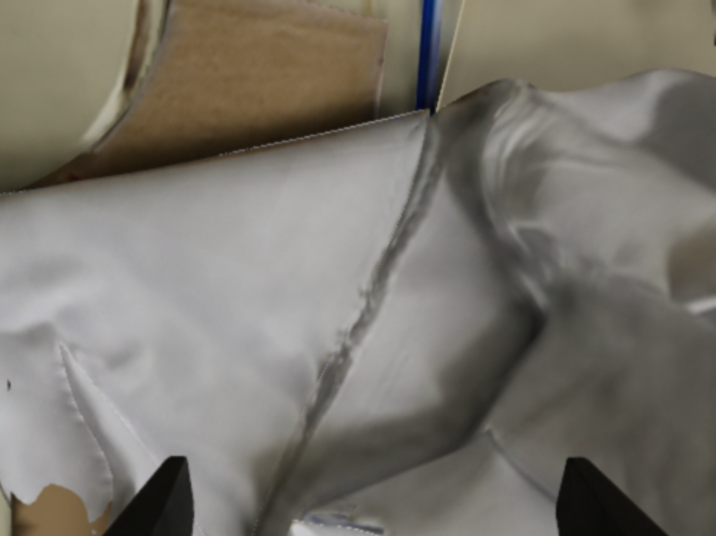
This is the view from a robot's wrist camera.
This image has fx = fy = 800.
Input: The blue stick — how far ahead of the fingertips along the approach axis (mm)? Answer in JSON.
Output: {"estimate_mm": 153}
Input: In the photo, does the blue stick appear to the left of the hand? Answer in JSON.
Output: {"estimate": false}
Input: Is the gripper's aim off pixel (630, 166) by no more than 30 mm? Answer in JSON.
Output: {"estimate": false}
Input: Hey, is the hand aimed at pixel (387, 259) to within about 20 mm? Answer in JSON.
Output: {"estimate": false}
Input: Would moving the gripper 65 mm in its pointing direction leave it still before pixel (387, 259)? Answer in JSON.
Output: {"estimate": true}
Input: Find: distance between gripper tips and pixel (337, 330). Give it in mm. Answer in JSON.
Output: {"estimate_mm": 115}
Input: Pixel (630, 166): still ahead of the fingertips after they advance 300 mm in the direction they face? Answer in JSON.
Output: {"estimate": false}
